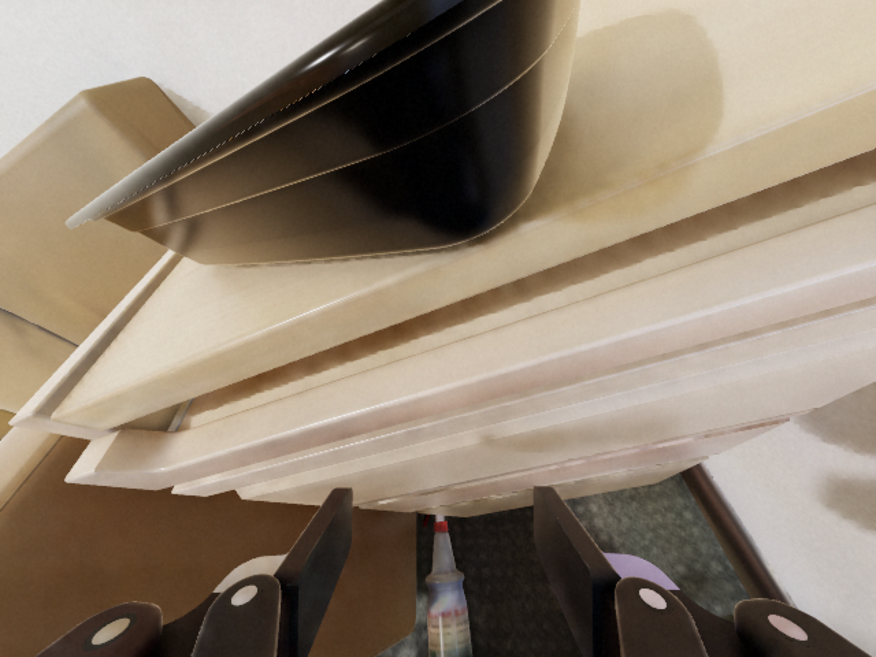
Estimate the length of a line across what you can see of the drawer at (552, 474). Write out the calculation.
Actual span ≈ 39.0 cm
Edge pixels: (382, 510), (773, 429)
Span in pixels = √((773 - 382)² + (510 - 429)²) = 399 px
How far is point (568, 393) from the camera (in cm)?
10.6
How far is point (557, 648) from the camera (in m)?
0.482
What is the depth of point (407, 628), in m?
0.454
